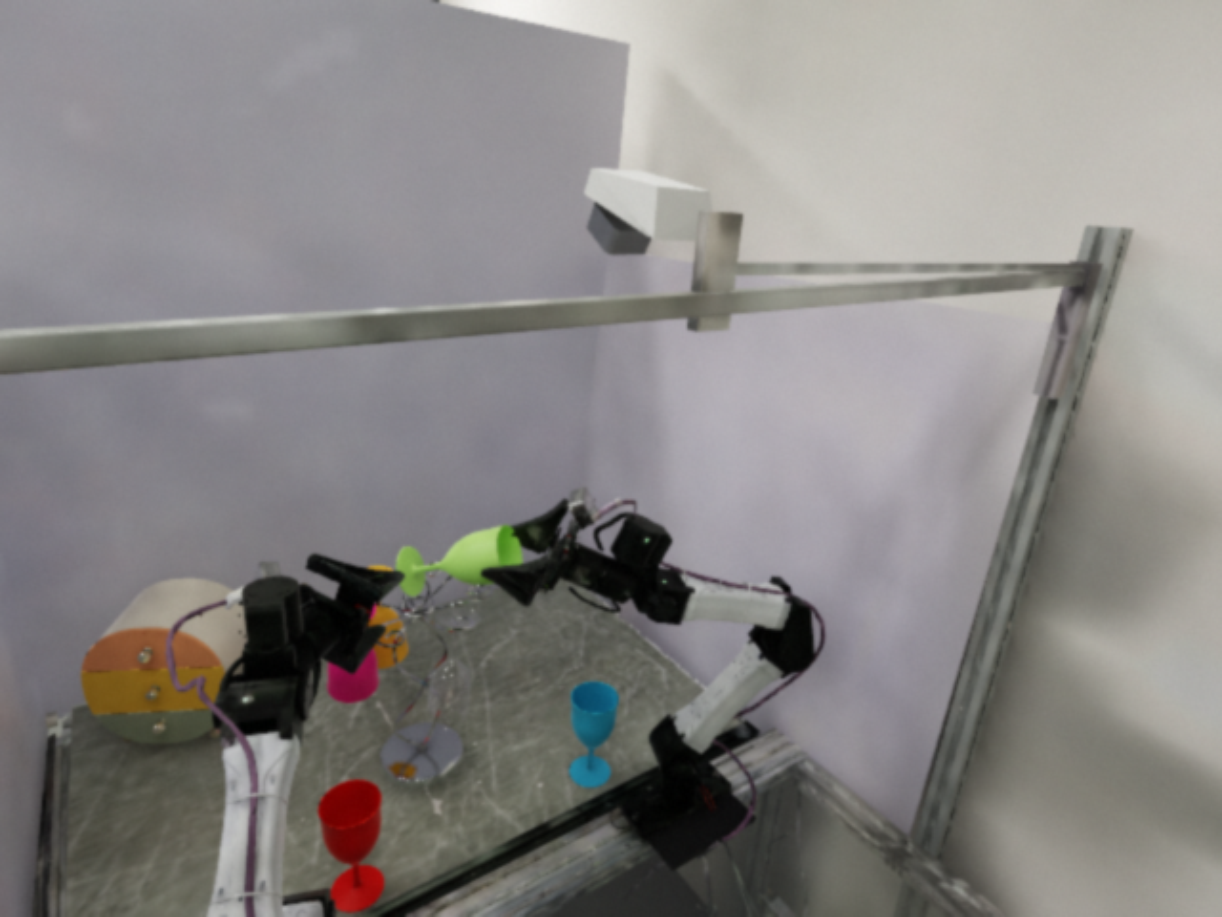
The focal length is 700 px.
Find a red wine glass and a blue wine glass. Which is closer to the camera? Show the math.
Red wine glass: at (359, 805), depth ≈ 103.5 cm
Blue wine glass: at (590, 730), depth ≈ 119.8 cm
Compare the depths: 103.5 < 119.8
Answer: red wine glass
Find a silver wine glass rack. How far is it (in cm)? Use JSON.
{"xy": [405, 753], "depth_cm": 126.6}
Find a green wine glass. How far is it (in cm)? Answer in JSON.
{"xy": [476, 556], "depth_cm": 99.1}
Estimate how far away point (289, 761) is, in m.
0.69
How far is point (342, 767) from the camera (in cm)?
125.5
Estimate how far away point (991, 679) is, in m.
1.09
